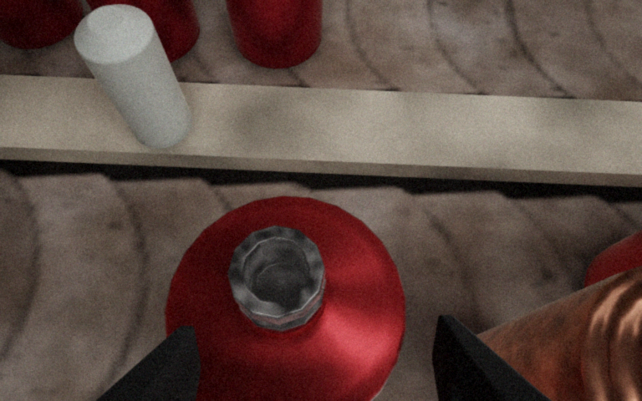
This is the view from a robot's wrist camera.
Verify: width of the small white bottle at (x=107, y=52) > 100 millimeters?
No.
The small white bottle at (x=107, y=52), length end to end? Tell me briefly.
Around 104 millimeters long.
